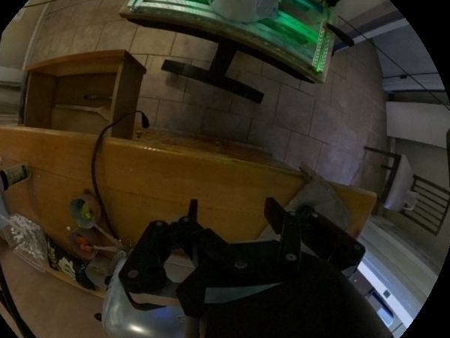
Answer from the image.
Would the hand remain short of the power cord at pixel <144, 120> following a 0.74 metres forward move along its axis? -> no
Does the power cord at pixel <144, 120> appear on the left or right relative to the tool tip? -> I'd say left.
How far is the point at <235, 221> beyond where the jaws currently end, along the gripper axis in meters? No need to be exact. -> Around 0.10 metres forward.
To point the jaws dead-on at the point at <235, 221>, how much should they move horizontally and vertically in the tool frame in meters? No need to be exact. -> I'd say 0.03 metres to the right and 0.09 metres down.
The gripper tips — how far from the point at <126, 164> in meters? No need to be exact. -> Roughly 0.18 metres.
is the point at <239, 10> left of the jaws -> no
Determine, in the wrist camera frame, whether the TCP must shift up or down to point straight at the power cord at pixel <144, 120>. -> I'd say up.
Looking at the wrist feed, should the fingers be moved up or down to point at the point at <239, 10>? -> Up, toward the point at <239, 10>.
